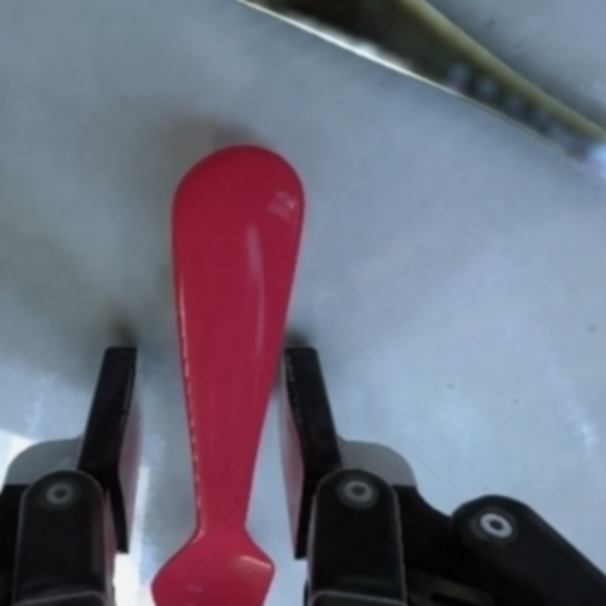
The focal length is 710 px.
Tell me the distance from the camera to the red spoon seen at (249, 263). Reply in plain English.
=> Approximately 119 millimeters.
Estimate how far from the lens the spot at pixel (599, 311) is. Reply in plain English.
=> Its depth is about 148 millimeters.
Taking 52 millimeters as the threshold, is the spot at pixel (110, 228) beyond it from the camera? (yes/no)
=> yes
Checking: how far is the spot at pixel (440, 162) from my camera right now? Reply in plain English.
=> The depth is 122 millimeters.
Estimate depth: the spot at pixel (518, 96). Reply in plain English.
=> About 105 millimeters from the camera.
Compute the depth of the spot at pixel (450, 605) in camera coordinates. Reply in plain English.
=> Looks like 104 millimeters.
